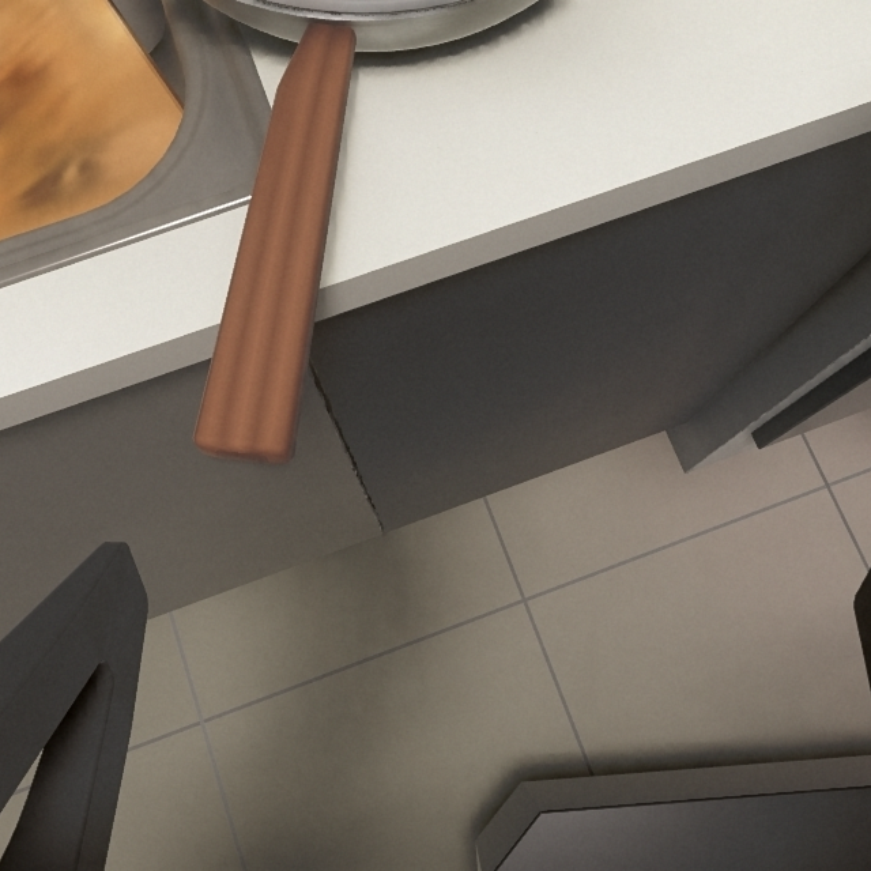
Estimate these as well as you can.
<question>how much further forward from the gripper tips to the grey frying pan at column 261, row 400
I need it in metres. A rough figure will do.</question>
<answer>0.12</answer>
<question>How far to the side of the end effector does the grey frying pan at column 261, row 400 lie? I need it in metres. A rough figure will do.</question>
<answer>left by 0.06</answer>
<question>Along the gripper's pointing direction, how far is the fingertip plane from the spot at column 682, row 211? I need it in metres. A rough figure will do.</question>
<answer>0.33</answer>
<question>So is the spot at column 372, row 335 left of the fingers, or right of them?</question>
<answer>left</answer>
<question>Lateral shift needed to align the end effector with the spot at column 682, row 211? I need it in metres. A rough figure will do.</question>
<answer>right by 0.12</answer>
